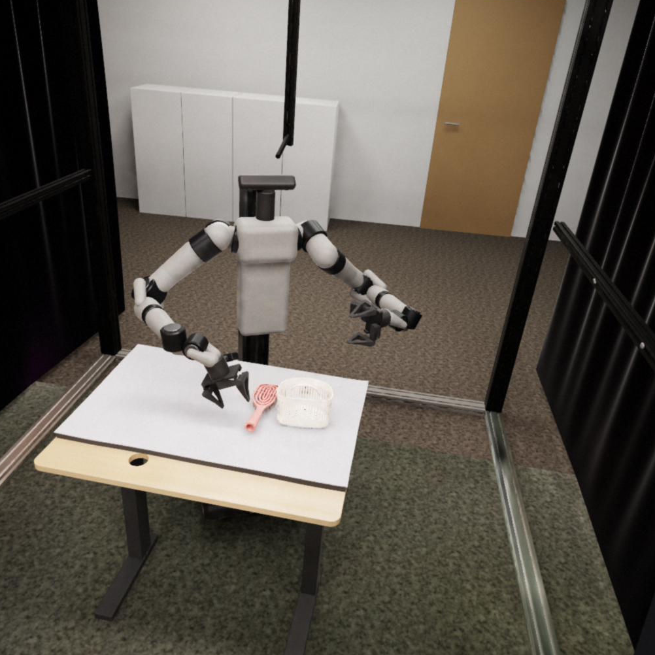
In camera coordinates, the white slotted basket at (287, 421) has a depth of 1.63 m.
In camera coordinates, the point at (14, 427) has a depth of 2.57 m.
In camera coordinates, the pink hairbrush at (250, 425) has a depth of 1.61 m.
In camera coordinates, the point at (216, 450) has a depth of 1.53 m.
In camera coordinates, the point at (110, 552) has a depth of 2.02 m.
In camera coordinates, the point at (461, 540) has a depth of 2.20 m.
